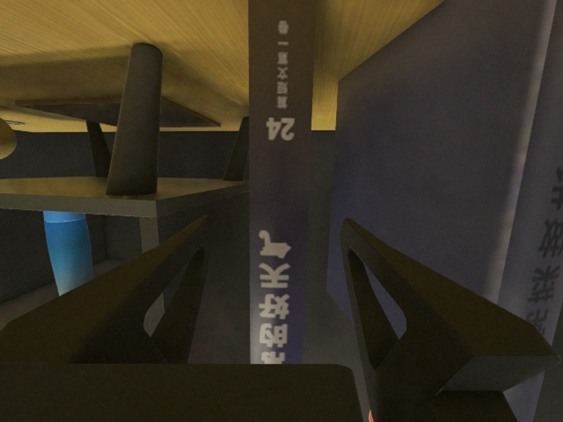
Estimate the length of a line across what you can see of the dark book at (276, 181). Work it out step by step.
Actual size: about 3.5 cm
Endpoints: (249, 181), (309, 181)
Size in pixels = 309 - 249 = 60 px
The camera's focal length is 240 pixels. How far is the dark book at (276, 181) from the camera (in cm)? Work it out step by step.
Depth = focal length * actual size / size in pixels = 240 * 3.5 / 60 = 14.0 cm
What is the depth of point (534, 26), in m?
0.094
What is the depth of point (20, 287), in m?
0.405
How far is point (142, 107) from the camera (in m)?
0.192
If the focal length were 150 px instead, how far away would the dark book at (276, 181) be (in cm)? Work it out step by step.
Depth = focal length * actual size / size in pixels = 150 * 3.5 / 60 = 8.8 cm
